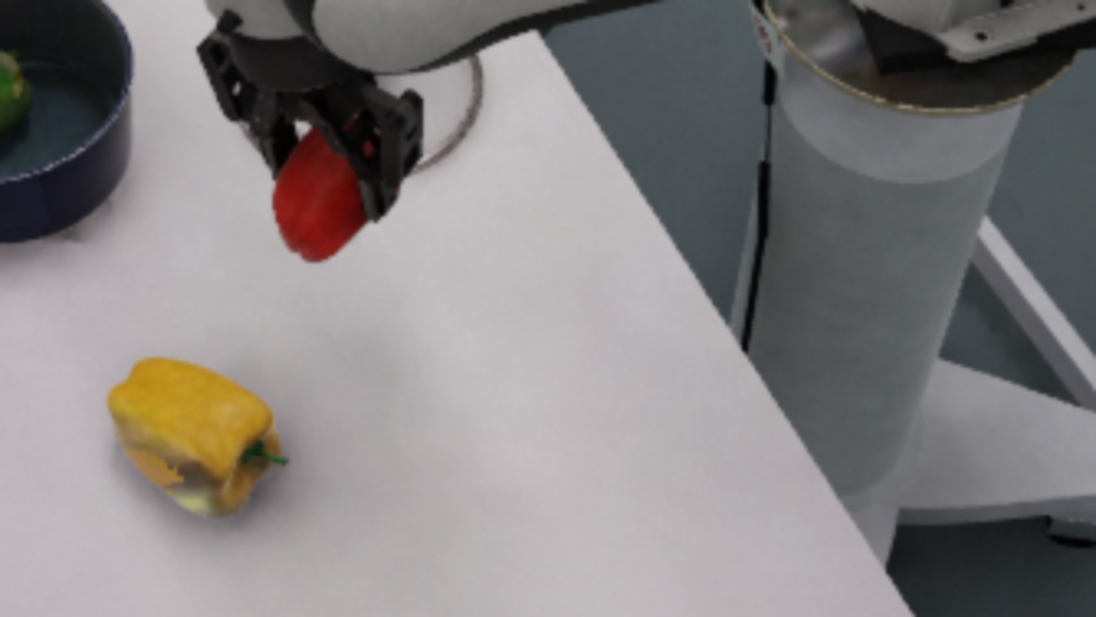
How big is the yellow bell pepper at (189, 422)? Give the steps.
Physical size ≈ 9.7 cm
Opposite edges: (134, 367), (252, 485)
Apparent size = √((252 - 134)² + (485 - 367)²) = 167 px
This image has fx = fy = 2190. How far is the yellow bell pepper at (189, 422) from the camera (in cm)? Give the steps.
Distance from the camera = focal length × physical size / apparent size = 2190 × 9.7 / 167 = 127.2 cm
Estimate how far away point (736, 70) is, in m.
2.492
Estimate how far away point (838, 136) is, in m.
1.607
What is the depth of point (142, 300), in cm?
138.3
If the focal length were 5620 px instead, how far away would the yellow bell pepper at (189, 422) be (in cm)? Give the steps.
Distance from the camera = focal length × physical size / apparent size = 5620 × 9.7 / 167 = 326.4 cm
